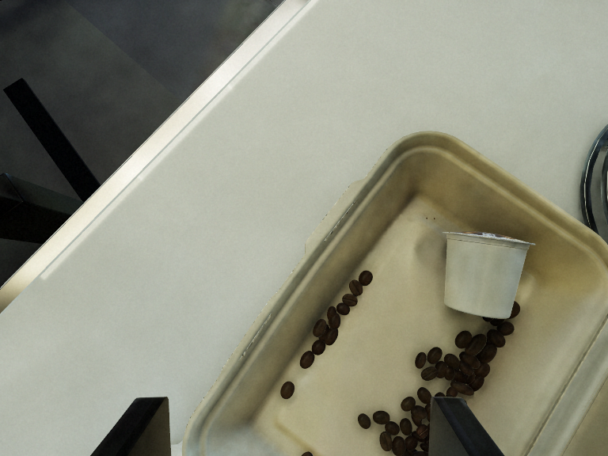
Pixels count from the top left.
more distant: the surface at (343,2) or the small cup near (476,257): surface at (343,2)
estimated depth of the surface at (342,156) (millimetres): 257
the surface at (23,103) depth beyond the surface at (434,422) (millimetres): 942
camera depth of the surface at (466,360) (millimetres): 232
the surface at (23,103) → the small cup near (476,257) length (millimetres): 1267
distance camera to the surface at (355,427) (millimetres): 229
